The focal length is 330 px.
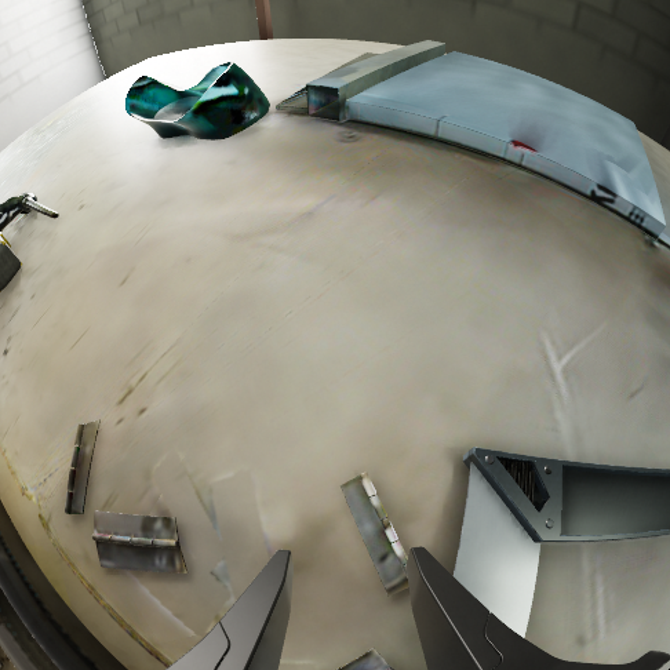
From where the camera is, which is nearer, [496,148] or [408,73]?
[496,148]

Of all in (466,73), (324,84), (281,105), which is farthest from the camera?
(466,73)

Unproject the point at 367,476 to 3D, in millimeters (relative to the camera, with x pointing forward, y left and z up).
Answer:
(133, -14, -61)

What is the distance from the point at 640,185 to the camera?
0.792 ft

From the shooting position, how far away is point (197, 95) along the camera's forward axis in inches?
13.42

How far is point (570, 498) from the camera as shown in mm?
112

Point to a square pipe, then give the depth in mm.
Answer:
(377,68), 324 mm

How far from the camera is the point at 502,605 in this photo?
0.290 ft

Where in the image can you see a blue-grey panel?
[506,108]

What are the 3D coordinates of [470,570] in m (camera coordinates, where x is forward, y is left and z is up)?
(0.100, -0.054, -0.094)

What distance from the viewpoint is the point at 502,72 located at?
44.1cm

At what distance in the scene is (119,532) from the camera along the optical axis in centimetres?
11.7

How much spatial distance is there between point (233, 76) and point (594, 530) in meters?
0.437

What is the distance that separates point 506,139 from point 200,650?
15.37 inches

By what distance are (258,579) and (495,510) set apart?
0.329 ft

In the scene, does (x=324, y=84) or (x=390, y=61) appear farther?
(x=390, y=61)

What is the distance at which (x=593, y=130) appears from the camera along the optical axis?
1.039 feet

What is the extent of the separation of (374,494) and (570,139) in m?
0.434

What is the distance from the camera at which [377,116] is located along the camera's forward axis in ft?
0.984
